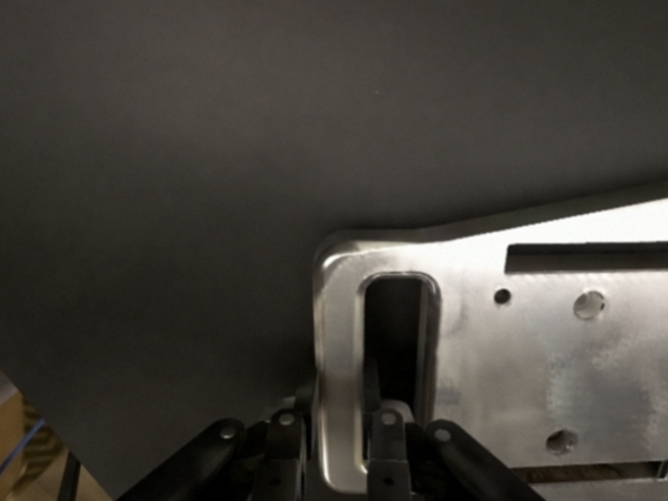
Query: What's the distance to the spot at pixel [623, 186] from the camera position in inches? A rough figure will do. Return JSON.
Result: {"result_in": 7}
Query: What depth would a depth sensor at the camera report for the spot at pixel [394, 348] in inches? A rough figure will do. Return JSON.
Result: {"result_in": 8}
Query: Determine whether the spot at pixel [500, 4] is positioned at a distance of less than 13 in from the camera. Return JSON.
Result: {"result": true}
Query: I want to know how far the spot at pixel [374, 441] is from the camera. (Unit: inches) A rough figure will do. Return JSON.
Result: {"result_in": 5}
